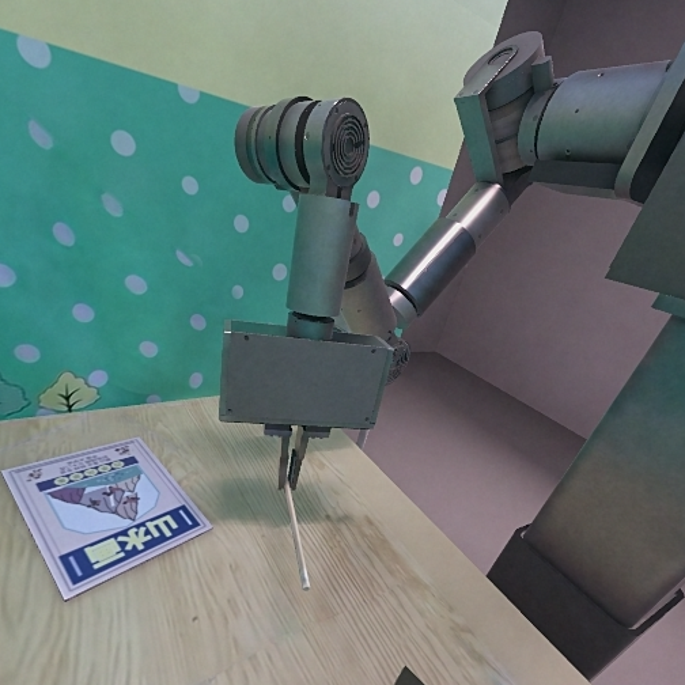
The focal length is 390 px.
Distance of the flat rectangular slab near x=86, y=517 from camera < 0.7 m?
Yes

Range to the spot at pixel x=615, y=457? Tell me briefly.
Estimated at 0.436 m.

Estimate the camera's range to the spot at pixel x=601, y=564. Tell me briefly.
Maybe 0.432 m.

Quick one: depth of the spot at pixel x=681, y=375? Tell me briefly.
Looks like 0.402 m.

